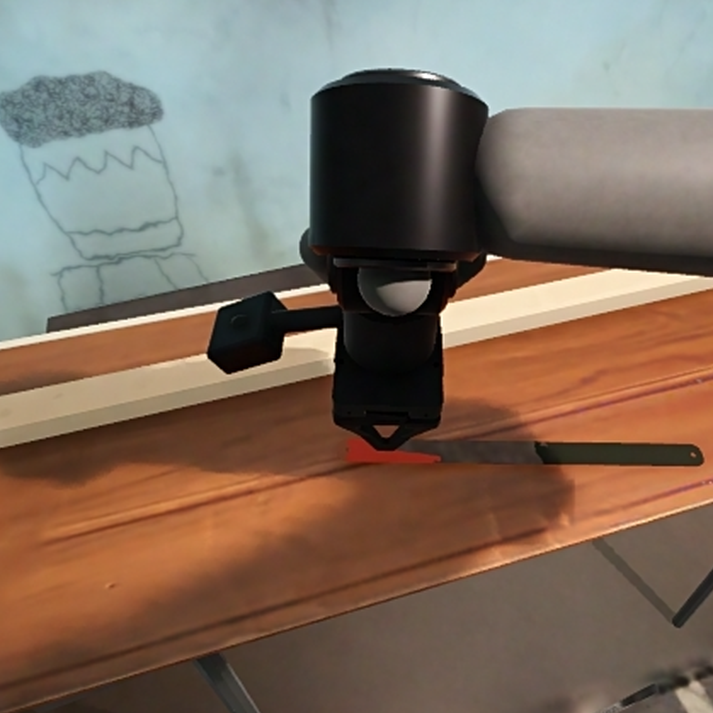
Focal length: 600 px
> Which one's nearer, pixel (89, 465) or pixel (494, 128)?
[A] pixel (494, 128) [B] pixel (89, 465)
A
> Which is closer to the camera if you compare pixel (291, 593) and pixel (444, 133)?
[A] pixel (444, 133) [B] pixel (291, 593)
A
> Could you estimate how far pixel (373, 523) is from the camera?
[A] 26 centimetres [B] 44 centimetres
B
